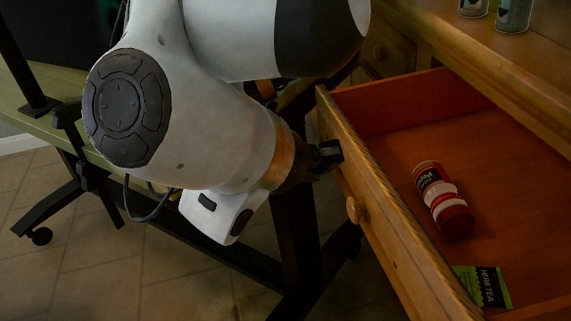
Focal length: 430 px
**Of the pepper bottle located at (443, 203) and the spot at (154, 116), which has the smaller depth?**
The spot at (154, 116), by the look of it.

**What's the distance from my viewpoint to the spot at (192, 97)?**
I'd say 25.5 cm.

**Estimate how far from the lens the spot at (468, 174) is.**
It's roughly 74.9 cm from the lens.

